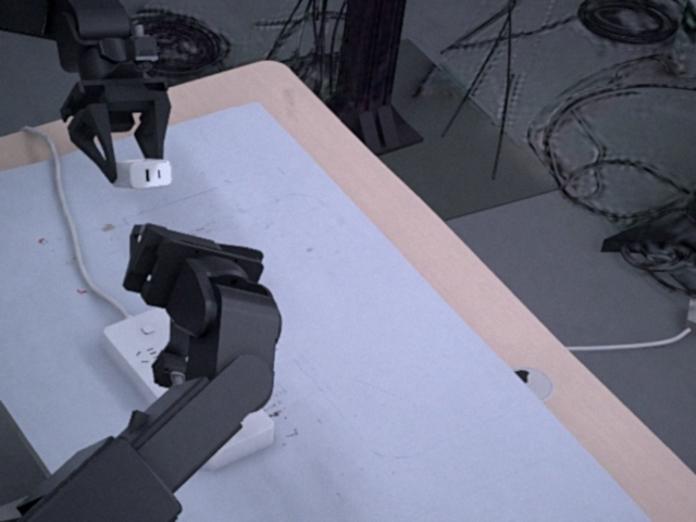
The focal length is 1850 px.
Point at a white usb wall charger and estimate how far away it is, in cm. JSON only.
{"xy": [127, 170], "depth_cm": 187.2}
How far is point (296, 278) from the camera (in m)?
2.115
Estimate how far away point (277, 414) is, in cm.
195.0
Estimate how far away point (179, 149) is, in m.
2.273
